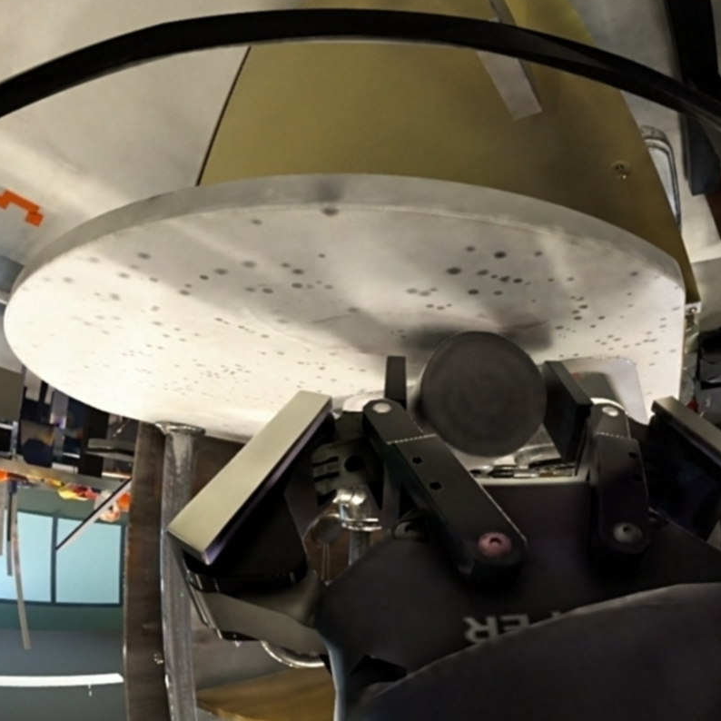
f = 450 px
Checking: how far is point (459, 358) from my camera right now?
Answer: 14.4 cm.
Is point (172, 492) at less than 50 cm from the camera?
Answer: Yes.
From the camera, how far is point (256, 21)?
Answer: 3.0 cm.
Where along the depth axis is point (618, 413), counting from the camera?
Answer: 11.3 cm.
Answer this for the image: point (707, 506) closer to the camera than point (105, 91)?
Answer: Yes.
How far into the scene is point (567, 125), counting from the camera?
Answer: 18.8 cm.
